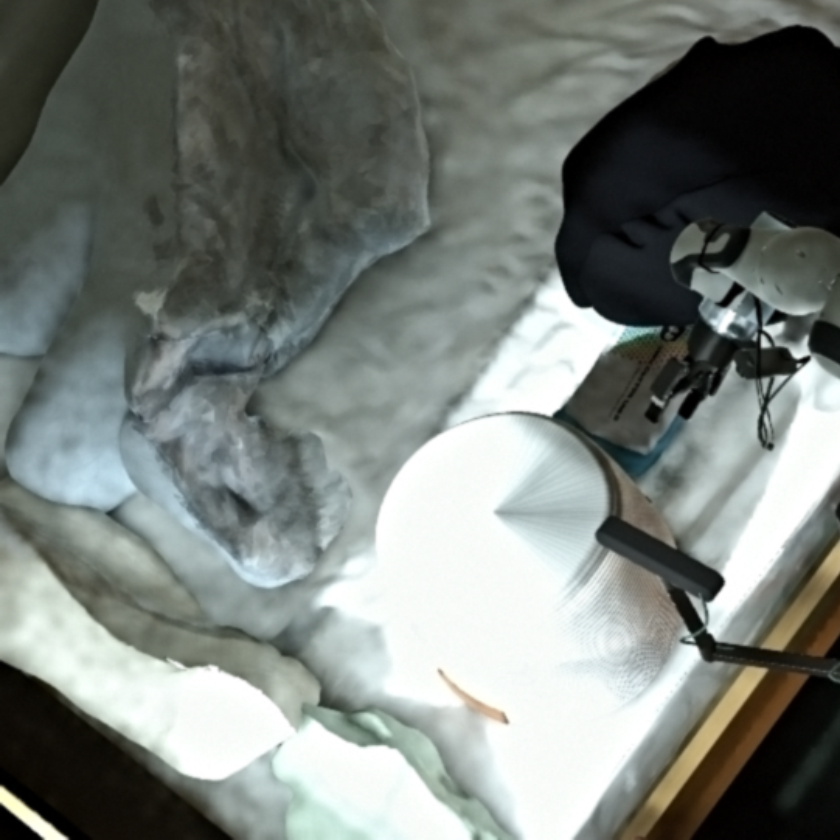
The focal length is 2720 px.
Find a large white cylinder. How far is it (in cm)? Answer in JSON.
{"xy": [555, 598], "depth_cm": 365.3}
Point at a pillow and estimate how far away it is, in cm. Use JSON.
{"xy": [183, 708], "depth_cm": 392.1}
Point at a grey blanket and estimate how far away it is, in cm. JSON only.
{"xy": [298, 163], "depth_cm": 435.8}
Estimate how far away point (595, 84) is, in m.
4.429
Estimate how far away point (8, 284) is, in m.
4.353
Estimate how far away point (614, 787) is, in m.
3.935
